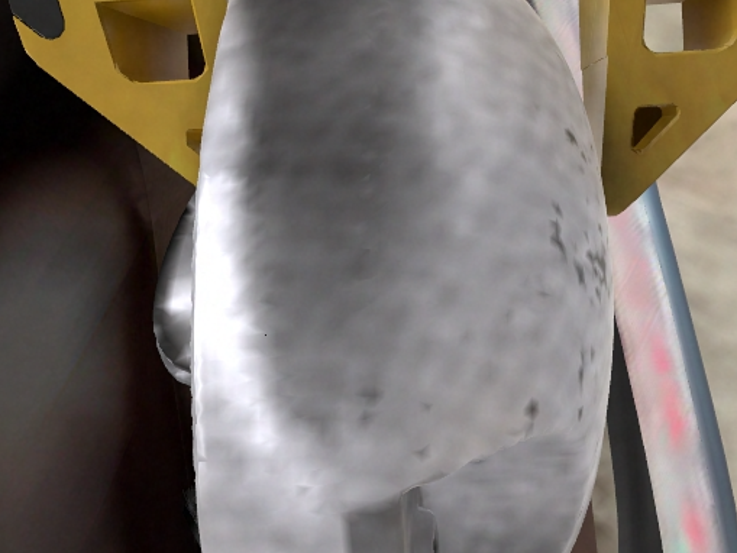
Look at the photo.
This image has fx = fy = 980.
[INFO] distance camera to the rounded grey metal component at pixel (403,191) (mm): 89
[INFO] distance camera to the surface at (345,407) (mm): 84
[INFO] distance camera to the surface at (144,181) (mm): 464
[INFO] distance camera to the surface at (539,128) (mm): 99
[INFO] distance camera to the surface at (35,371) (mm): 376
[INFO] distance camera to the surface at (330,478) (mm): 84
